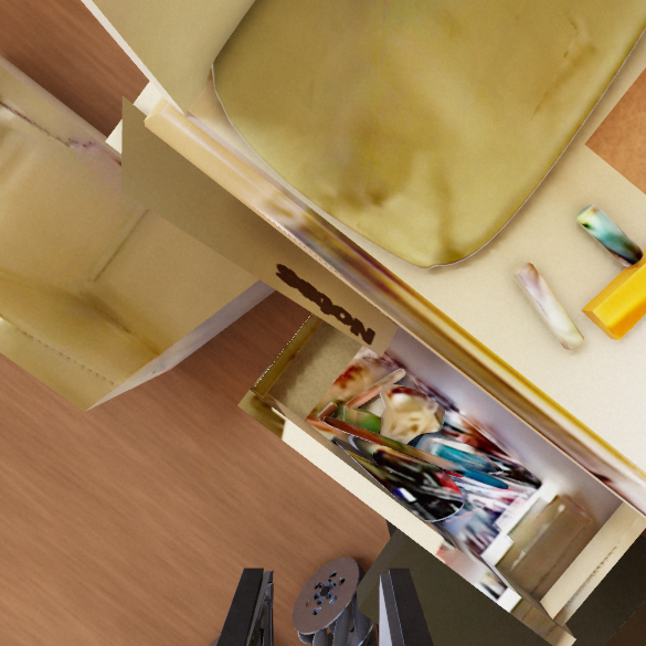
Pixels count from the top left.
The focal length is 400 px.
Query: If you measured from the camera, would the small rounded bar at pixel <590, 222> or point <478, 509> be closer? Return JSON.
Result: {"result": "small rounded bar at pixel <590, 222>"}
Query: If you measured from the camera, would point <30, 606> or the yellow block at pixel <635, 287> be closer? Return JSON.
Result: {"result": "yellow block at pixel <635, 287>"}
Query: If you measured from the camera, would point <39, 299> or point <297, 539> be closer? Return JSON.
Result: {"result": "point <39, 299>"}
Query: If you measured from the camera, would point <231, 405> or point <147, 266> be closer? Return JSON.
Result: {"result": "point <147, 266>"}
Query: How far away from the viewer does point <335, 321> sit in cm? Return JSON.
Result: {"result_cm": 28.1}
